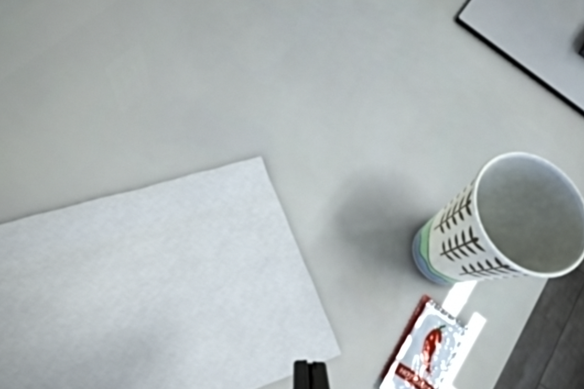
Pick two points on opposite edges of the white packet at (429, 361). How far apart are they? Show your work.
Real size ~ 4.5 cm
Edge pixels: (402, 347), (448, 371)
Size in pixels = sqrt((448 - 402)**2 + (371 - 347)**2) = 52 px
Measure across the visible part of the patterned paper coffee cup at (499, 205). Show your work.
Real size ~ 8.5 cm
Edge pixels: (496, 156), (504, 277)
Size in pixels = sqrt((504 - 496)**2 + (277 - 156)**2) = 121 px
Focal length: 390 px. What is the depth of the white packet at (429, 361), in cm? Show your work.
Distance = focal length * real size / size in pixels = 390 * 4.5 / 52 = 33.8 cm
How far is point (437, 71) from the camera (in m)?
0.428
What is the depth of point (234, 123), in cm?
36.0
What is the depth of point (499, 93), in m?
0.437
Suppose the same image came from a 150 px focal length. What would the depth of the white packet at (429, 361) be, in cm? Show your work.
Distance = focal length * real size / size in pixels = 150 * 4.5 / 52 = 13.0 cm
